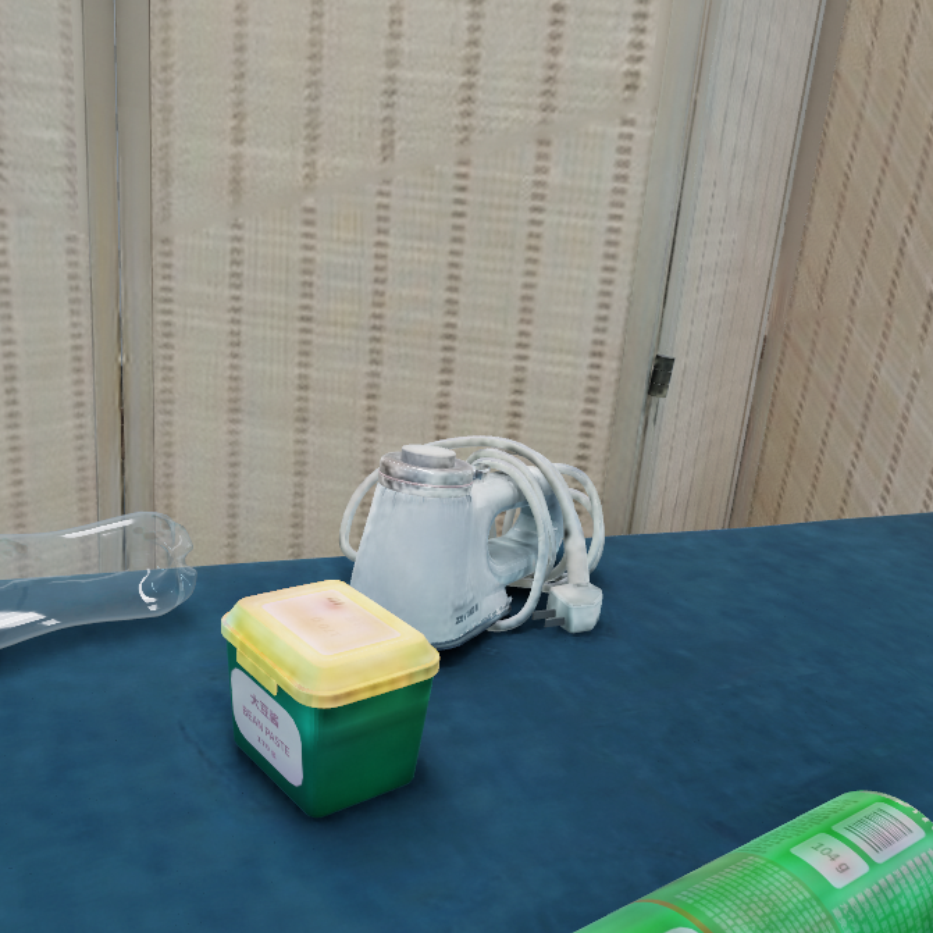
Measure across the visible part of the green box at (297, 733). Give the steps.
Actual size ≈ 8.8 cm
Edges: (232, 722), (418, 754)
Size in the image = sqrt((418 - 232)^2 + (754 - 722)^2) = 189 px
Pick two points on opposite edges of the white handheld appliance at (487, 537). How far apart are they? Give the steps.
Actual size ≈ 17.5 cm
Edges: (346, 556), (603, 523)
Size in the image = sqrt((603 - 346)^2 + (556 - 523)^2) = 259 px
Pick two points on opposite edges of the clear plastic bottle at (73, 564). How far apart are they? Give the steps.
Actual size ≈ 5.2 cm
Edges: (69, 528), (82, 623)
Size in the image = sqrt((82 - 69)^2 + (623 - 528)^2) = 96 px
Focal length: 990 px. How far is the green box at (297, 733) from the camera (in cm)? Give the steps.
Distance from the camera = focal length * actual size / size in the image = 990 * 8.8 / 189 = 46.1 cm
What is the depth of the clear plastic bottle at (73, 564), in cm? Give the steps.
Distance from the camera = focal length * actual size / size in the image = 990 * 5.2 / 96 = 53.6 cm
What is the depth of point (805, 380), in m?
1.342
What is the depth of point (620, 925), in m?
0.292
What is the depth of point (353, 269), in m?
0.859
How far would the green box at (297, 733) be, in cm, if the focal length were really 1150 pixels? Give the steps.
Distance from the camera = focal length * actual size / size in the image = 1150 * 8.8 / 189 = 53.5 cm
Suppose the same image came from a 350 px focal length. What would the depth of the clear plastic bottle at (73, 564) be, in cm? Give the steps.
Distance from the camera = focal length * actual size / size in the image = 350 * 5.2 / 96 = 19.0 cm
